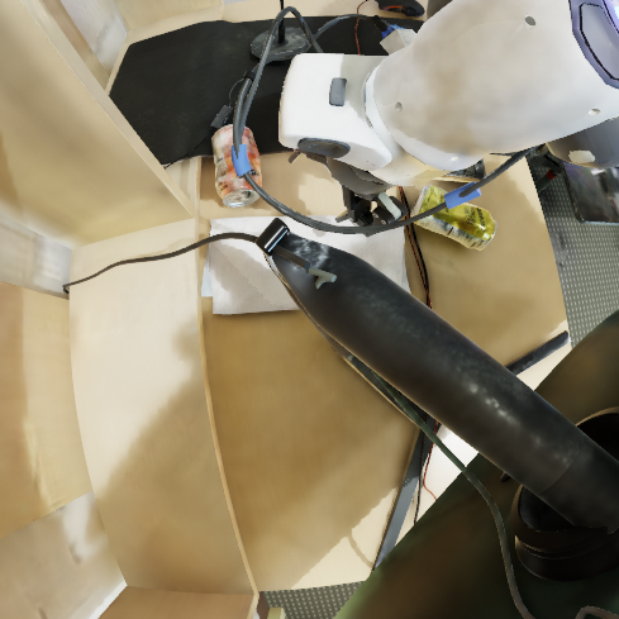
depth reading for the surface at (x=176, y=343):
18.6 inches.
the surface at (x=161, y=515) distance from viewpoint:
17.1 inches.
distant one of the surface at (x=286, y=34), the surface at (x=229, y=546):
The surface at (x=286, y=34).
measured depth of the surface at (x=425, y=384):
6.2 inches.
